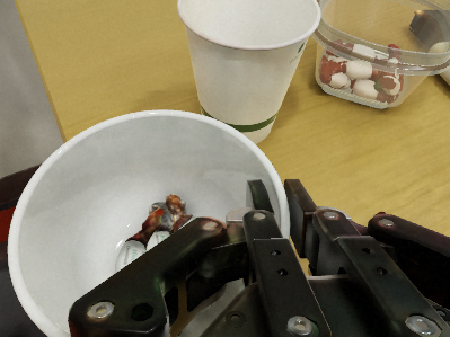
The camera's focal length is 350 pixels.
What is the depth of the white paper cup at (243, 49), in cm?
22.3
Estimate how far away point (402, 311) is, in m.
0.076
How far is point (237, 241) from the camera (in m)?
0.120
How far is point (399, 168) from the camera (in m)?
0.281
